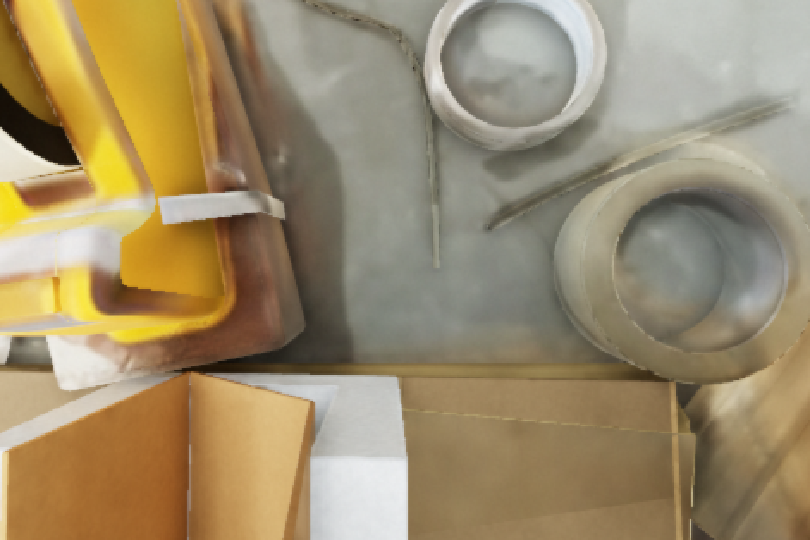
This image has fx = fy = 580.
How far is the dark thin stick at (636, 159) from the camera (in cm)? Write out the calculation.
Physical span: about 17.1 cm
Opposite edges: (485, 222), (790, 97)
Span in the image = sqrt((790 - 485)^2 + (222 - 97)^2) = 330 px
Distance from the camera = focal length * physical span / span in the image = 580 * 17.1 / 330 = 30.1 cm
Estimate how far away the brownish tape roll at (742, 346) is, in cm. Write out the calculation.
Physical span: about 10.1 cm
Opposite edges: (686, 158), (686, 383)
Span in the image = 383 - 158 = 225 px
Distance from the camera = focal length * physical span / span in the image = 580 * 10.1 / 225 = 26.0 cm
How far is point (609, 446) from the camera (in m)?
0.268
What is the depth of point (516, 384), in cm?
27.4
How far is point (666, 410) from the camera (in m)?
0.267
